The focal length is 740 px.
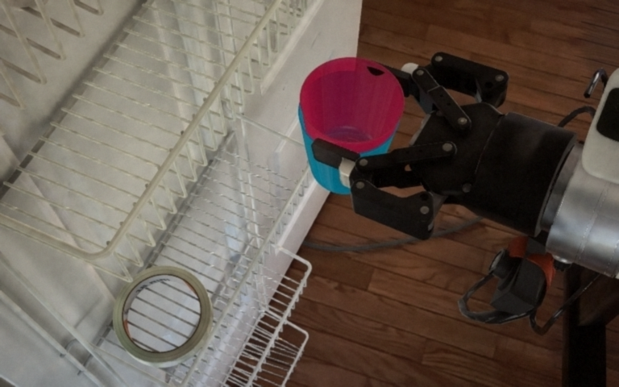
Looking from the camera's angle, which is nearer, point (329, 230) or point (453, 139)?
point (453, 139)

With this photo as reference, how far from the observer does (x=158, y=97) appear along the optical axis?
66.9 cm

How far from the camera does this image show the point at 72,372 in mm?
742

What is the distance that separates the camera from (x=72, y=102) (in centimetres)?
52.5

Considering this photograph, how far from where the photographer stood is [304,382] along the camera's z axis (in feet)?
4.917

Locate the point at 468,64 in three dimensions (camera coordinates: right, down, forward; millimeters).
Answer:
(118, -96, 548)

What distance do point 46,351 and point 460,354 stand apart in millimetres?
1035

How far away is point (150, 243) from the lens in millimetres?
470

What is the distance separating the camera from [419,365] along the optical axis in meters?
1.513

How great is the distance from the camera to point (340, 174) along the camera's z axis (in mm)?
522

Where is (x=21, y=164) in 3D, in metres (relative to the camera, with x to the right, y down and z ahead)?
(-0.195, -0.019, 0.501)

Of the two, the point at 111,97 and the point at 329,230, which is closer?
the point at 111,97

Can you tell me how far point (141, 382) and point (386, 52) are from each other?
3.837 feet

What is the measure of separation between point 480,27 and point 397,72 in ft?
4.736

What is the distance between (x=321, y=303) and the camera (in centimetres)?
157.4

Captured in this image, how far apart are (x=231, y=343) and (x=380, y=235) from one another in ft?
1.466

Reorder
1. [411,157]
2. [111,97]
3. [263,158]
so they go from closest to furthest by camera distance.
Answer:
[411,157], [111,97], [263,158]

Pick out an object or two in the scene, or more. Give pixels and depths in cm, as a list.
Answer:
- tape roll [205,300]: 75.0 cm
- pink cup [341,116]: 61.6 cm
